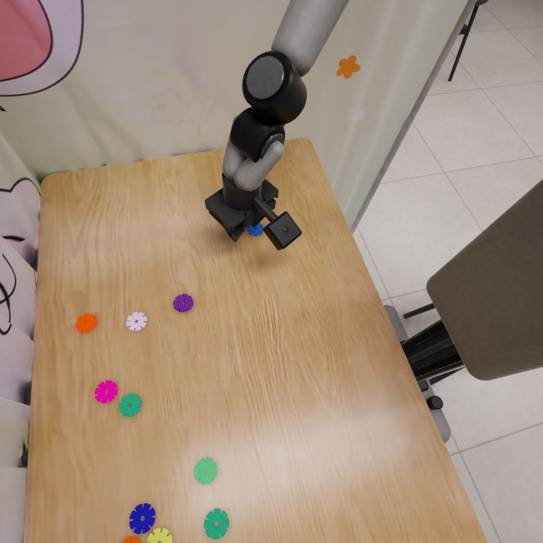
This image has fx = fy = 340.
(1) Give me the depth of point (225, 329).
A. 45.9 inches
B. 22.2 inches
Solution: B. 22.2 inches
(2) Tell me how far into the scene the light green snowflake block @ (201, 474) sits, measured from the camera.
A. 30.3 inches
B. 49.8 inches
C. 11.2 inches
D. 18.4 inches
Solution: D. 18.4 inches
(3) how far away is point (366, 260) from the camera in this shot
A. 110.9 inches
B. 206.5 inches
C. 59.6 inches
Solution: C. 59.6 inches
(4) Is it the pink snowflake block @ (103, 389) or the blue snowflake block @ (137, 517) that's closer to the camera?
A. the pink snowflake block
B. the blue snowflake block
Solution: B. the blue snowflake block
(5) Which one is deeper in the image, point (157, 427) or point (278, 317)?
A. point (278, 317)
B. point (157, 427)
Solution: A. point (278, 317)
